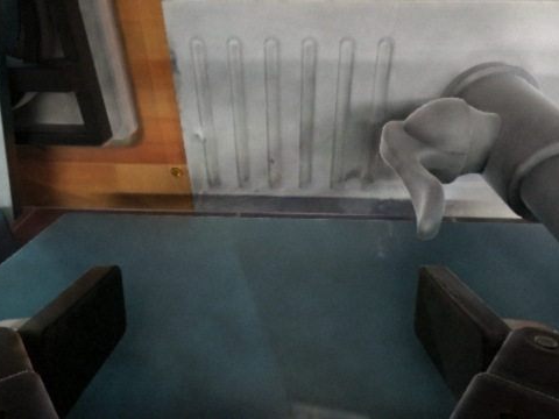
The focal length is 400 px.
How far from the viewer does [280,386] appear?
0.11m

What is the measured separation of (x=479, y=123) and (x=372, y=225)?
6.1cm

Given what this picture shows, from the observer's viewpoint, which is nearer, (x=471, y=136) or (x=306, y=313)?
(x=306, y=313)

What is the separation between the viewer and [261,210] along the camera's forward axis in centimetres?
24.8

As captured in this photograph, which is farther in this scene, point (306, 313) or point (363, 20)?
point (363, 20)

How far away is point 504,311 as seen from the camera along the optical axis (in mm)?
131

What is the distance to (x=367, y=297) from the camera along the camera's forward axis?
0.14 m

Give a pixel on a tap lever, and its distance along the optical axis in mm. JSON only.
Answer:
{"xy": [444, 136], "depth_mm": 149}

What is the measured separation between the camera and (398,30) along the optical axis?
185 mm

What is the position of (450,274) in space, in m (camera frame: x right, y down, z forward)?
(0.045, 0.017, 0.104)

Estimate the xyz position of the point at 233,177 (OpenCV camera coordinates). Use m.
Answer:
(-0.027, -0.019, 0.236)

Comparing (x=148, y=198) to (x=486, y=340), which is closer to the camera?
(x=486, y=340)

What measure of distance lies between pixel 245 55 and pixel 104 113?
7.6 cm

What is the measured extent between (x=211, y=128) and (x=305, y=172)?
2.35 inches

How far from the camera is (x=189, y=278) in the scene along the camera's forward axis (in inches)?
5.85

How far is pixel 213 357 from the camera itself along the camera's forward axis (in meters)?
0.12

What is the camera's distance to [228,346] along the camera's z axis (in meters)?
0.12
